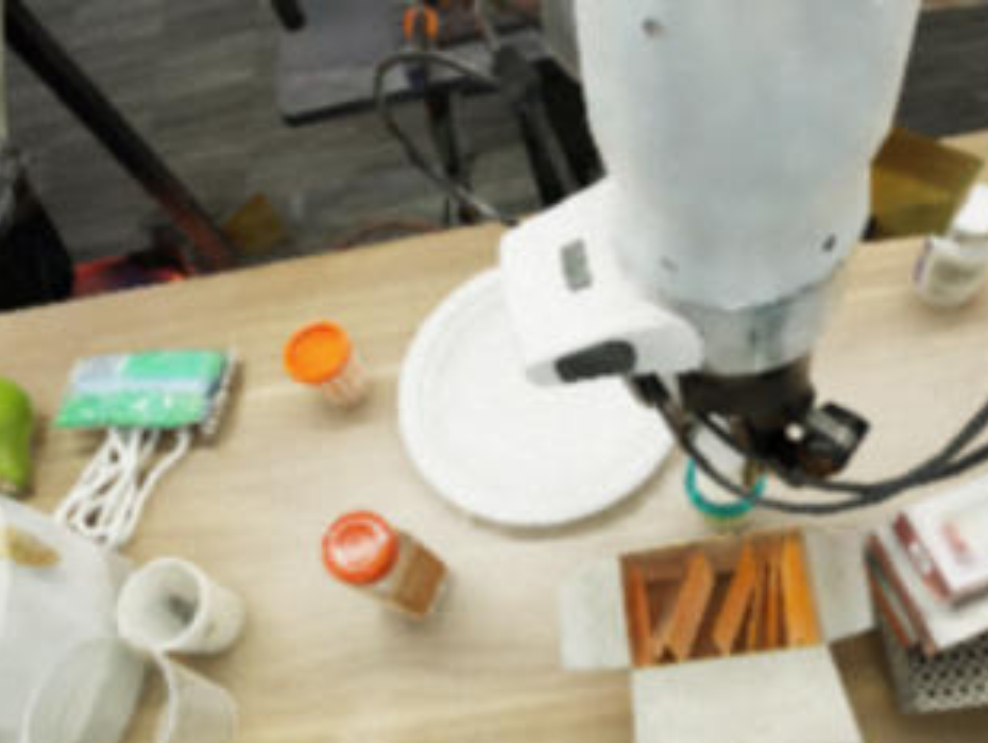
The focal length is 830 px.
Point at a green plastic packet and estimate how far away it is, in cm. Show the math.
Position in the image: (199, 381)
Endpoints: (66, 385), (225, 389)
Size in the image = √((225 − 66)² + (389 − 385)²) = 159 px
Actual size ≈ 13.1 cm
Distance = focal length × actual size ÷ size in the image = 830 × 13.1 ÷ 159 = 68.4 cm
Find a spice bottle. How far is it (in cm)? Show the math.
Position in the image: (403, 581)
Endpoints: (379, 603), (414, 538)
Size in the image = √((414 − 379)² + (603 − 538)²) = 74 px
Actual size ≈ 4.7 cm
Distance = focal length × actual size ÷ size in the image = 830 × 4.7 ÷ 74 = 52.7 cm
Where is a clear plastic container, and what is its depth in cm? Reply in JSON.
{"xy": [100, 728], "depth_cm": 53.1}
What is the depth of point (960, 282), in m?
0.57
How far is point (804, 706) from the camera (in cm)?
42.2
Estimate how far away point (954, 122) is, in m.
1.93
